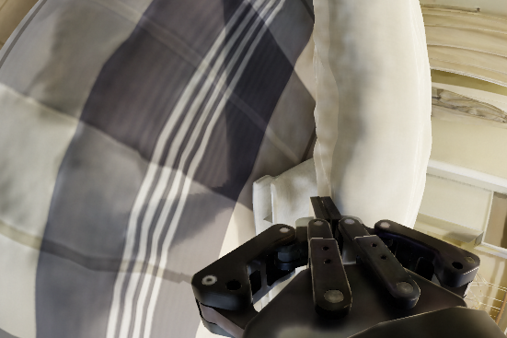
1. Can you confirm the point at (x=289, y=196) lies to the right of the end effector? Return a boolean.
false
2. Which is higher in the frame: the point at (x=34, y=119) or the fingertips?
the point at (x=34, y=119)
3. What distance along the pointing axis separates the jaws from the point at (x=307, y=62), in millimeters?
139 millimeters
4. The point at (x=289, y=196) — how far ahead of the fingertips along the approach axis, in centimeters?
7.5 centimeters
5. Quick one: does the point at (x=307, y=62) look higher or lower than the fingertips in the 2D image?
higher
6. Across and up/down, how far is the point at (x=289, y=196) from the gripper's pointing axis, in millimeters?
left 16 millimeters / down 20 millimeters
